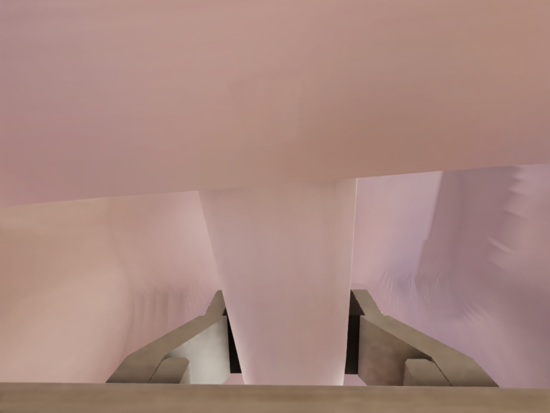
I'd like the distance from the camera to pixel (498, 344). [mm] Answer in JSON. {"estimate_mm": 86}
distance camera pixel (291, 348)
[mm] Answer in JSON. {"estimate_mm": 54}
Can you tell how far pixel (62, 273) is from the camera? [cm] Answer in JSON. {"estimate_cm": 8}
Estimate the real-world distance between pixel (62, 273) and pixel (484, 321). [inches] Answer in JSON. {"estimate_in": 5}
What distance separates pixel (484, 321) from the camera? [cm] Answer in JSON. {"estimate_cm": 9}
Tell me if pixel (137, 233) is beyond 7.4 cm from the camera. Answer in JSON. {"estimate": true}
